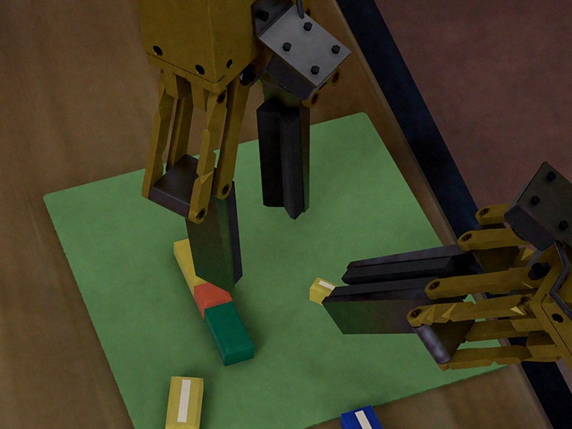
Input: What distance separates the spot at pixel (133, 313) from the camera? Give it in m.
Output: 0.940 m
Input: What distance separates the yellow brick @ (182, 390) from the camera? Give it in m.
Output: 0.893 m
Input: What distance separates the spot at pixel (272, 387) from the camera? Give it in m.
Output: 0.911 m
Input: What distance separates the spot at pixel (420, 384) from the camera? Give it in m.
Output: 0.915 m
